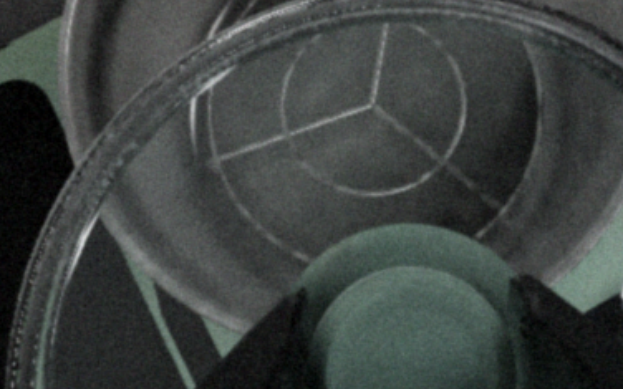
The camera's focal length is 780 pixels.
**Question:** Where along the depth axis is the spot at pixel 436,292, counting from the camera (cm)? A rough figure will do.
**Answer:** Approx. 11 centimeters.

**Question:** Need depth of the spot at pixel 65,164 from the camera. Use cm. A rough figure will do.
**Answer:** Approx. 31 centimeters.

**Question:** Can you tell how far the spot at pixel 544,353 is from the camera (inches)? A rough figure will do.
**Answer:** Approx. 4 inches.

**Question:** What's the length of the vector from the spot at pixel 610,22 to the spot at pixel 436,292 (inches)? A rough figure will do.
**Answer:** Approx. 5 inches.

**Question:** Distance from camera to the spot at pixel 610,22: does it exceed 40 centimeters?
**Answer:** No.

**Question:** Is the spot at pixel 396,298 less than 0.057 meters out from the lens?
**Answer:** No.

